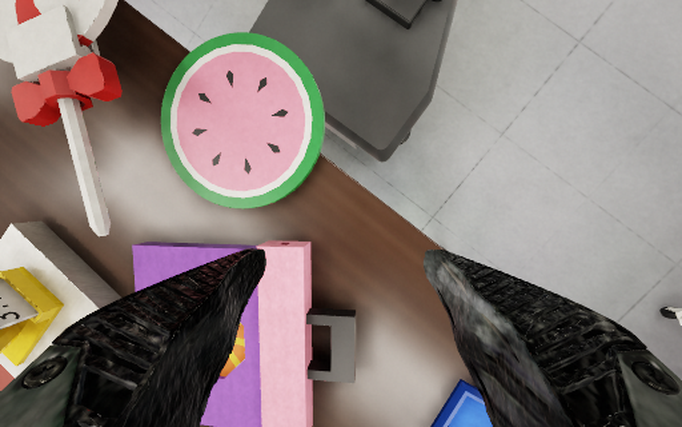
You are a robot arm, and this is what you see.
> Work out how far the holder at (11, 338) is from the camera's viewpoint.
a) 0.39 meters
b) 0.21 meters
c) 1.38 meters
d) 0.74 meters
b)
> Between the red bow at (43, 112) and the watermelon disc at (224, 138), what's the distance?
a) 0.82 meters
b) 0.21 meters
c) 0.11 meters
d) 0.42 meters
c)
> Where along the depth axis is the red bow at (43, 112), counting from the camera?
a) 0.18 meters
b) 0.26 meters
a)
